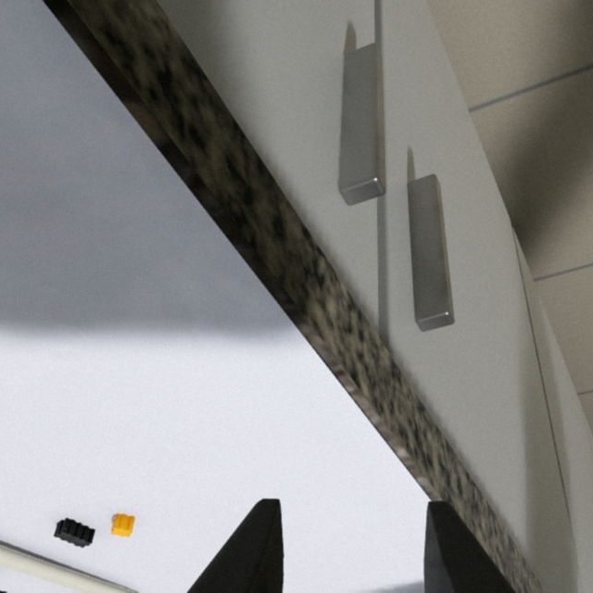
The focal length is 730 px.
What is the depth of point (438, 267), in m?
0.415
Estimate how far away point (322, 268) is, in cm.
20.3
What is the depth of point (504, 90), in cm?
105.6
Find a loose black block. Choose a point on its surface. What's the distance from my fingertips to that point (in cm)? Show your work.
Where the fingertips would meet: at (353, 531), depth ≈ 10.9 cm
Loose black block: at (77, 536), depth ≈ 26.9 cm
Ahead = object depth - fingertip depth = 26.9 - 10.9 = 16.0 cm
Right of the fingertips ≈ -9.7 cm
Down from the fingertips ≈ 5.3 cm
Total distance = sqrt(ahead^2 + right^2 + down^2) = sqrt(16.0^2 + (-9.7)^2 + 5.3^2) = 19.4 cm
